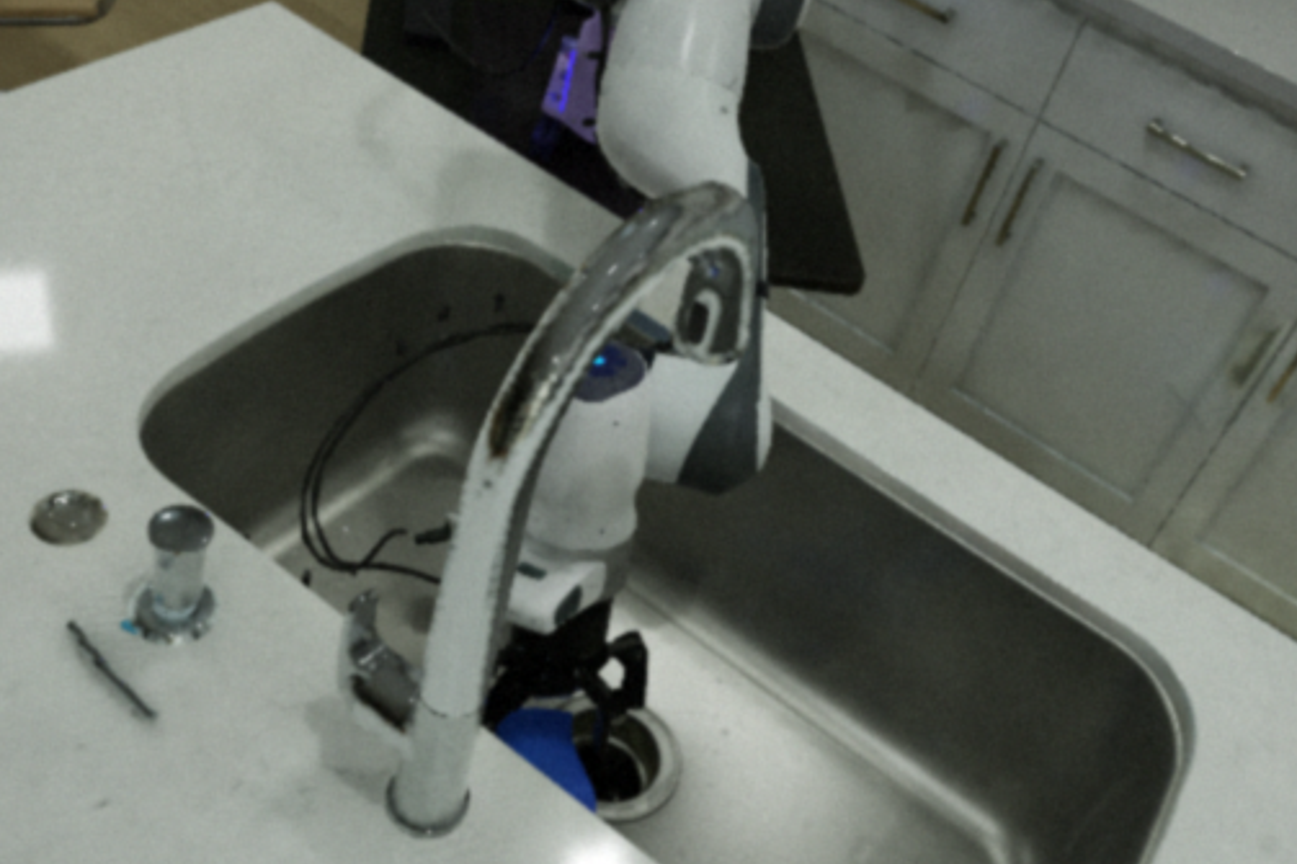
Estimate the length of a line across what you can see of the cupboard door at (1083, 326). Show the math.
Actual size ~ 47.0 cm
Opposite edges: (972, 265), (1237, 410)
Size in pixels = sqrt((1237 - 972)**2 + (410 - 265)**2) = 302 px
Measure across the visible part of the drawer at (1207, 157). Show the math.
Actual size ~ 16.8 cm
Opposite edges: (1187, 198), (1239, 98)
Size in pixels = sqrt((1239 - 1187)**2 + (198 - 98)**2) = 113 px
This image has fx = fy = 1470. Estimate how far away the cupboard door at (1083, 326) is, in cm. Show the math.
Depth = focal length * actual size / size in pixels = 1470 * 47.0 / 302 = 228.8 cm
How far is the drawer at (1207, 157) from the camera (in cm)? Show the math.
Depth = focal length * actual size / size in pixels = 1470 * 16.8 / 113 = 218.5 cm
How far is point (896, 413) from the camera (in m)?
1.245
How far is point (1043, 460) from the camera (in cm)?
250.8
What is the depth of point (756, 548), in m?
1.291
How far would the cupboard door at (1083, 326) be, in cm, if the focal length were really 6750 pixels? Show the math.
Depth = focal length * actual size / size in pixels = 6750 * 47.0 / 302 = 1050.5 cm
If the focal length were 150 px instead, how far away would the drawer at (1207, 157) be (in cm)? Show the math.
Depth = focal length * actual size / size in pixels = 150 * 16.8 / 113 = 22.3 cm
